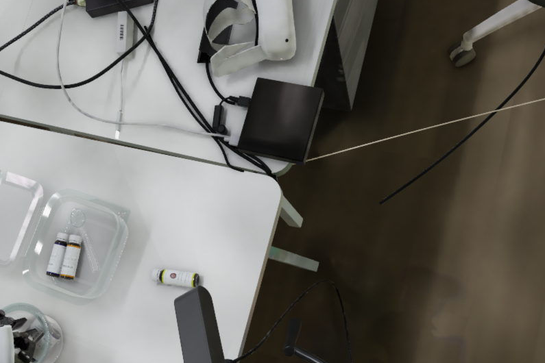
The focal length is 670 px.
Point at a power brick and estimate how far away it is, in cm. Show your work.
Pixel: (293, 113)
Edge pixels: (263, 157), (279, 80)
Size in pixels = √((279 − 263)² + (157 − 80)²) = 79 px
Physical size ≈ 13.4 cm
Distance from the camera = focal length × physical size / size in pixels = 670 × 13.4 / 79 = 113.6 cm
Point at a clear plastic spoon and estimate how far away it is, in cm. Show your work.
Pixel: (74, 218)
Edge pixels: (74, 208), (95, 271)
Size in pixels = √((95 − 74)² + (271 − 208)²) = 66 px
Physical size ≈ 12.4 cm
Distance from the camera = focal length × physical size / size in pixels = 670 × 12.4 / 66 = 125.9 cm
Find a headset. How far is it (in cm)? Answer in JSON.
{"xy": [280, 42], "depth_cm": 109.8}
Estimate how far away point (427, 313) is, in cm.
171.3
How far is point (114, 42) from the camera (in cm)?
127.0
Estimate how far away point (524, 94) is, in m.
1.761
